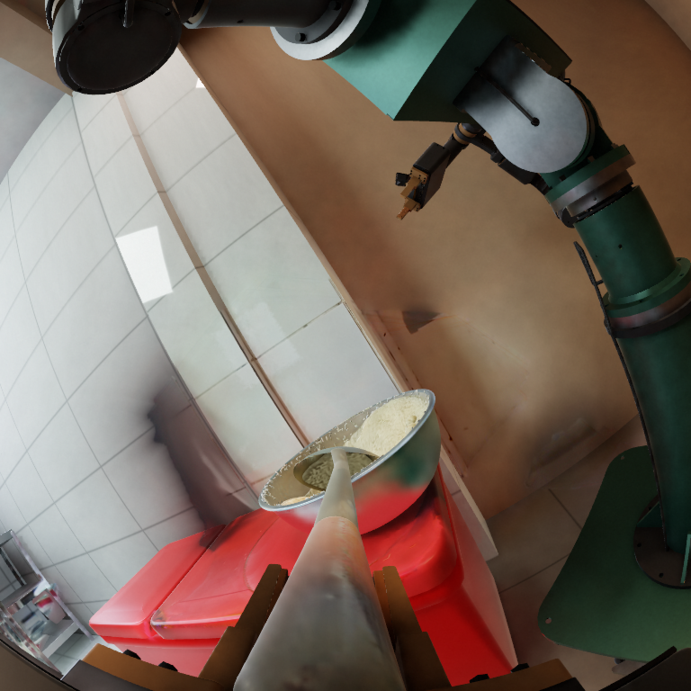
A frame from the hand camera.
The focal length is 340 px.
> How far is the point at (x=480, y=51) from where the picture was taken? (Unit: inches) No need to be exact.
9
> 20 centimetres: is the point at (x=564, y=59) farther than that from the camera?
yep
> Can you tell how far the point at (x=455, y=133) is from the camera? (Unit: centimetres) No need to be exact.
69
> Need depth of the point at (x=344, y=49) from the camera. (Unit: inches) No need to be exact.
9
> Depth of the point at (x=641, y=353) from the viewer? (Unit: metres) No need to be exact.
0.28
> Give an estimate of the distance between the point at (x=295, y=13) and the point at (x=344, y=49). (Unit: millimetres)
61
